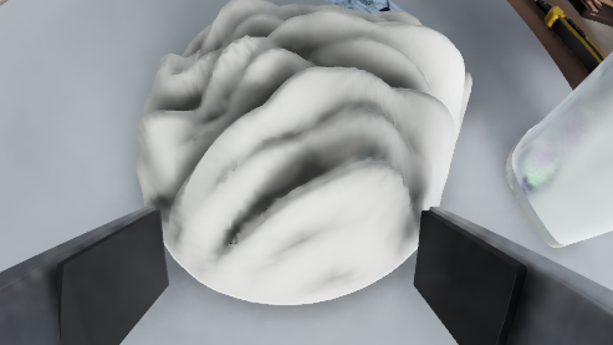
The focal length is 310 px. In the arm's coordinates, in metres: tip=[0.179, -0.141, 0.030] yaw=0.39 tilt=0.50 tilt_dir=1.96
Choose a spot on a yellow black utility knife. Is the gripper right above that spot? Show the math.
Yellow black utility knife: at (563, 30)
Going straight down, the gripper lands at: (292, 260)
Error right in the picture ≈ 0.267 m
Error up in the picture ≈ 0.191 m
Picture right, in the arm's axes = (cos(yaw), sin(yaw)) = (cos(0.39), sin(0.39)) = (0.925, 0.380)
Picture up, in the arm's axes = (-sin(yaw), cos(yaw)) = (-0.380, 0.925)
Move = error right × picture right + error up × picture up = 0.267 × (0.925, 0.380) + 0.191 × (-0.380, 0.925) = (0.174, 0.278) m
Target = tip + move = (0.179, -0.141) + (0.174, 0.278) = (0.353, 0.137) m
Distance to move = √(0.174² + 0.278²) = 0.328 m
Lined up (within 0.02 m)? 0.328 ≥ 0.02, so no
